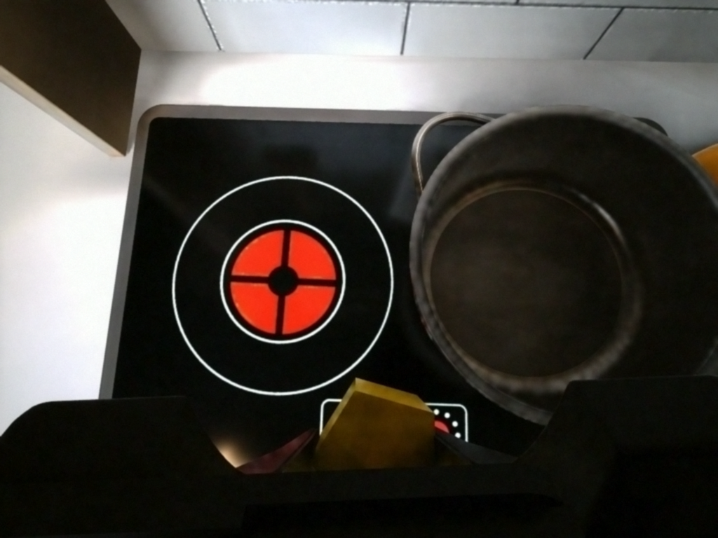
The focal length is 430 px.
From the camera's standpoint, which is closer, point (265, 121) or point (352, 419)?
point (352, 419)

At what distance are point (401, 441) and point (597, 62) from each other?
22.7cm

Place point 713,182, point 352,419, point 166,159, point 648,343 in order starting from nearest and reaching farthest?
point 352,419
point 713,182
point 648,343
point 166,159

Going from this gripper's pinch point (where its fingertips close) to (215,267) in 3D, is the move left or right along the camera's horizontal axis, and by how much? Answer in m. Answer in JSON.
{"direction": "left", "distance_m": 0.074}

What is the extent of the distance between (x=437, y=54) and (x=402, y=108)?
0.119ft

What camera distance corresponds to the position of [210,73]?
23.6 cm

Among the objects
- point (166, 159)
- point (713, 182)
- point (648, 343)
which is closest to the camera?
point (713, 182)

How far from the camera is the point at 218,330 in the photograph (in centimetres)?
20.7

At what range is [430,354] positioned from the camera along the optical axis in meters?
0.203

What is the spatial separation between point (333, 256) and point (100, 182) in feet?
0.425

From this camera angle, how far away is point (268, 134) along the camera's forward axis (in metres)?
0.226

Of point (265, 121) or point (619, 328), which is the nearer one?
point (619, 328)

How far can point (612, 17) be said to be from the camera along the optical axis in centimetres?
20.5

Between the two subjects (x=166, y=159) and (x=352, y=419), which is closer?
(x=352, y=419)

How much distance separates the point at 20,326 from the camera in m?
0.212

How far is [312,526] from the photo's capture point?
38 mm

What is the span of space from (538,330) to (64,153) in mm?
260

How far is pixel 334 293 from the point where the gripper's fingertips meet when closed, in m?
0.073

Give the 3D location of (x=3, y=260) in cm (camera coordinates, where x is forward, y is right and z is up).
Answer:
(21.9, -18.0, 0.4)

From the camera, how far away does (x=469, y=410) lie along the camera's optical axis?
19.8 cm

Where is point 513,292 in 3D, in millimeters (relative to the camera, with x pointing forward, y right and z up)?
(207, 74, -11)

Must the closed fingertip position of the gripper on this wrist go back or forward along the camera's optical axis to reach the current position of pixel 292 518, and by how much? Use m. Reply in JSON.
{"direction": "back", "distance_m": 0.119}

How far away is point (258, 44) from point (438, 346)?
0.615 ft

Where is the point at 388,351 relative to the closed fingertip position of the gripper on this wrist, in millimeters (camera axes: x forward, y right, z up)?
(47, 11, 22)

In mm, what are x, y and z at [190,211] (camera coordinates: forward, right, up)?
(218, -86, 29)

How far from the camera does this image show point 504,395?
0.150 metres

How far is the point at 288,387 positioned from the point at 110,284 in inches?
4.09
